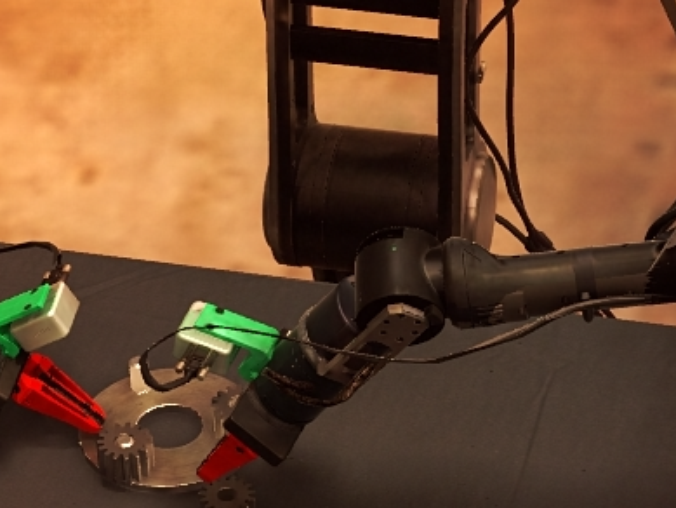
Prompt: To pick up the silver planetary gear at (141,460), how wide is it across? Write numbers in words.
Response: four centimetres

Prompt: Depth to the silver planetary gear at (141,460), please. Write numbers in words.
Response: three hundred thirty-three centimetres

